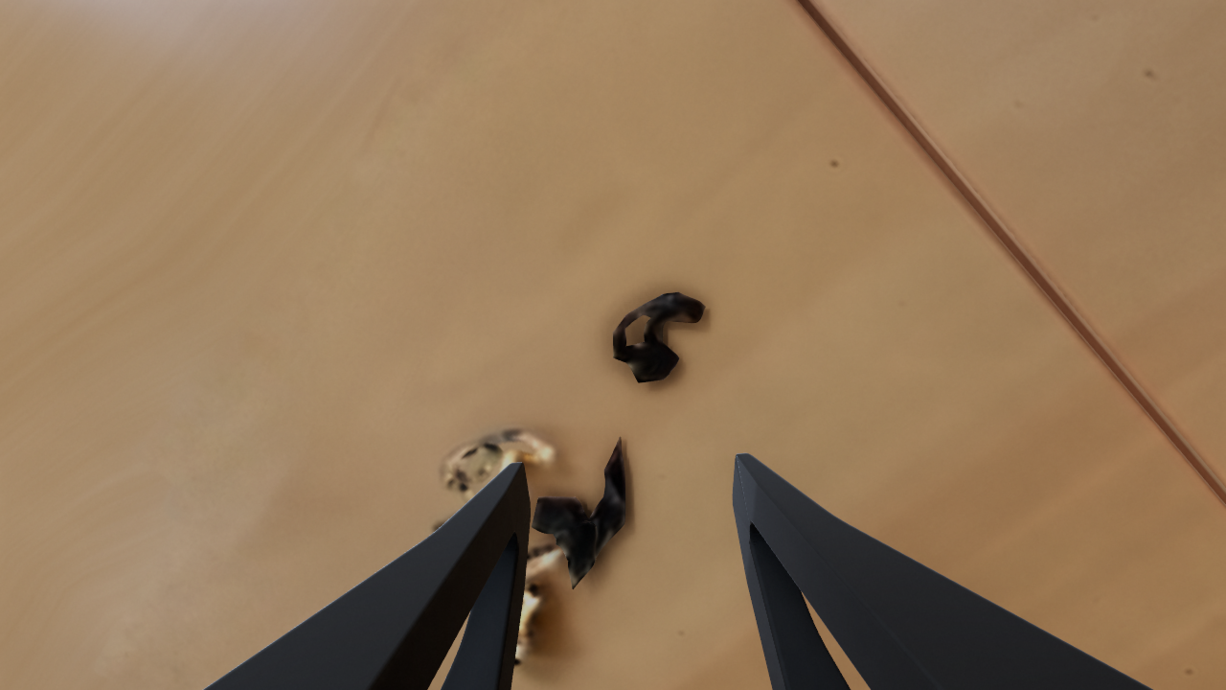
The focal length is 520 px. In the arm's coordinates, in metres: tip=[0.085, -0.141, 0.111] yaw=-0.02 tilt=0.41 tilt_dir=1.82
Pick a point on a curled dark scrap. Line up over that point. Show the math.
Curled dark scrap: at (645, 366)
Going straight down, the gripper lands at: (651, 401)
Error right in the image ≈ -0.001 m
Error up in the image ≈ 0.014 m
Image right, in the arm's axes = (cos(yaw), sin(yaw)) = (cos(-0.02), sin(-0.02)) = (1.000, -0.020)
Image up, in the arm's axes = (-sin(yaw), cos(yaw)) = (0.020, 1.000)
Move = error right * image right + error up * image up = -0.001 * (1.000, -0.020) + 0.014 * (0.020, 1.000) = (-0.001, 0.014) m
Goal = tip + move = (0.085, -0.141) + (-0.001, 0.014) = (0.084, -0.127) m
Distance to move = sqrt((-0.001)^2 + 0.014^2) = 0.014 m
Already lined up (within 0.02 m)? 0.014 < 0.02, so yes
